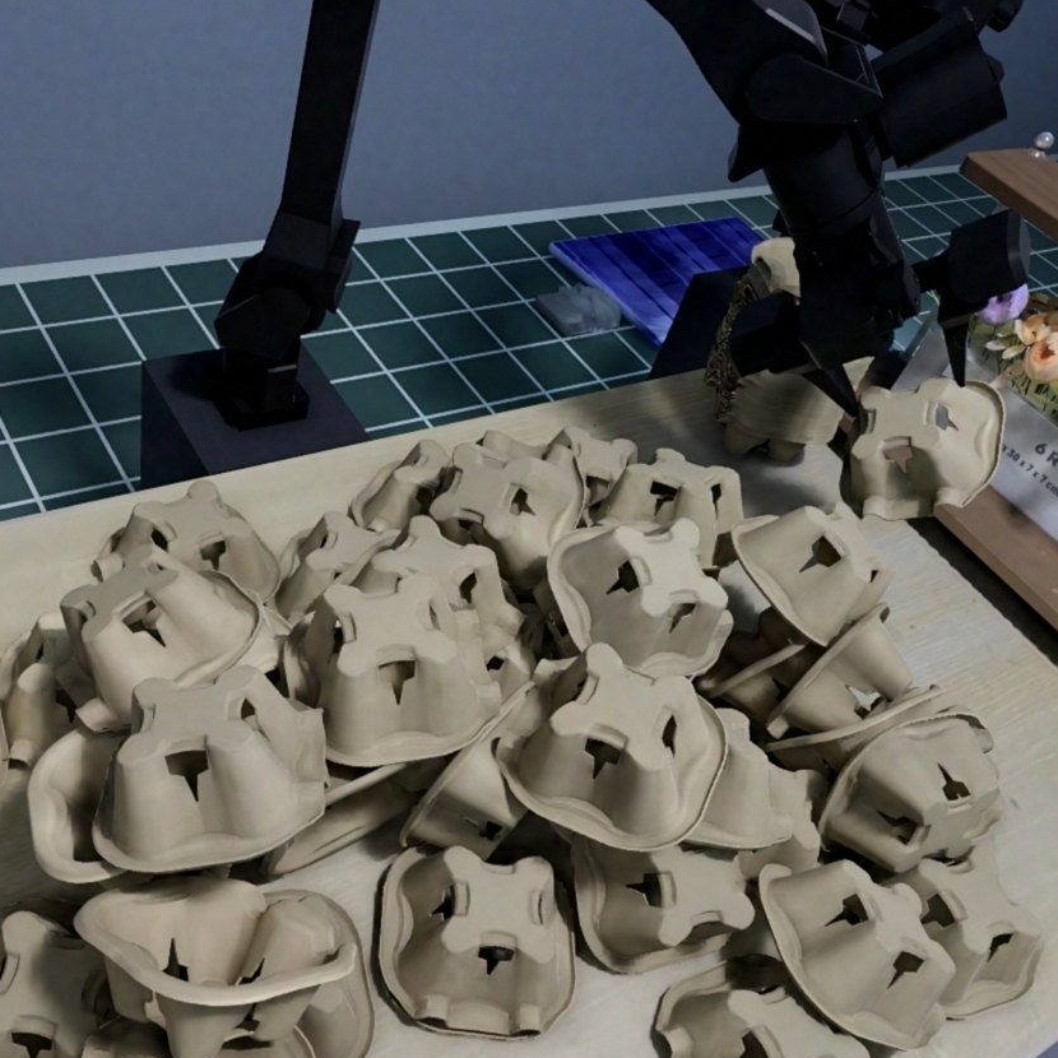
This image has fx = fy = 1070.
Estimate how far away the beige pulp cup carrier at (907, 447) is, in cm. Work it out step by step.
Physical size ≈ 11.1 cm
Opposite edges: (846, 440), (999, 460)
Size in pixels = √((999 − 846)² + (460 − 440)²) = 154 px
Depth = focal length × physical size ÷ size in pixels = 1070 × 11.1 ÷ 154 = 77.1 cm
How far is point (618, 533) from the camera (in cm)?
62.1
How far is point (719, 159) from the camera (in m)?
1.97
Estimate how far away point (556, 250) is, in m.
1.73
